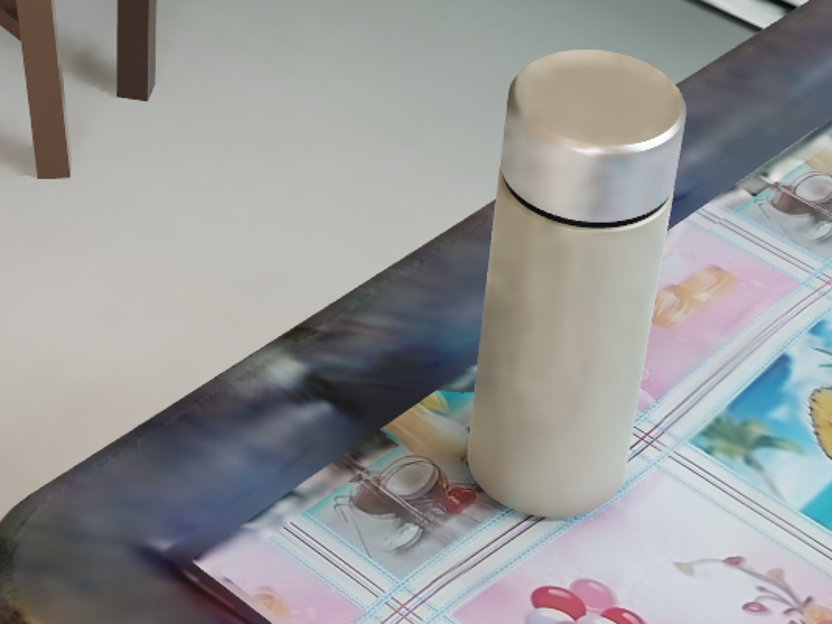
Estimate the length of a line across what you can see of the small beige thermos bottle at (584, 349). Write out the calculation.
Actual span ≈ 6.4 cm
Edges: (480, 336), (645, 358)
Apparent span = √((645 − 480)² + (358 − 336)²) = 166 px
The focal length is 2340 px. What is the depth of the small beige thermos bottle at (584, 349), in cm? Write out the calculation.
Depth = focal length × actual span ÷ apparent span = 2340 × 6.4 ÷ 166 = 90.2 cm
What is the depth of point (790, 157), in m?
1.141
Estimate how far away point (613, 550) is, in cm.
93.1
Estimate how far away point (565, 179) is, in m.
0.838
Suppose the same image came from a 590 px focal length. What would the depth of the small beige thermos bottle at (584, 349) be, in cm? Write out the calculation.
Depth = focal length × actual span ÷ apparent span = 590 × 6.4 ÷ 166 = 22.7 cm
